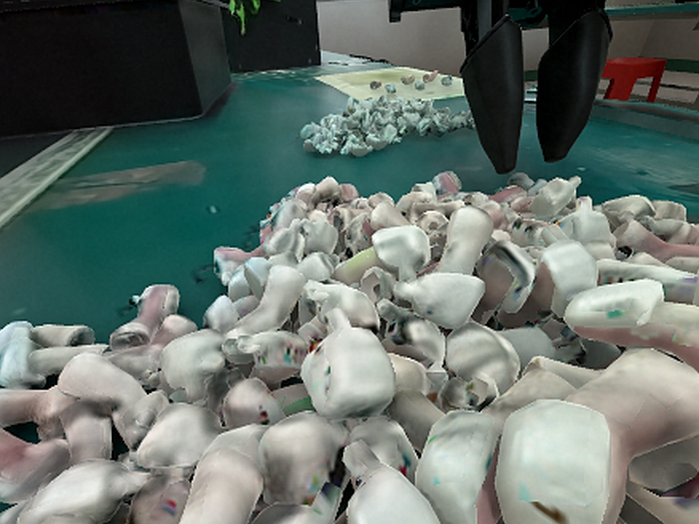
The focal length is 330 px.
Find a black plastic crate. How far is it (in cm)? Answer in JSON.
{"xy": [7, 82], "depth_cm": 29.6}
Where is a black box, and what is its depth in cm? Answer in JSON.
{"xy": [286, 32], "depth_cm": 62.5}
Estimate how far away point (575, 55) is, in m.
0.12
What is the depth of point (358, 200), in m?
0.13
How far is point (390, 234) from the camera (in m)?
0.07
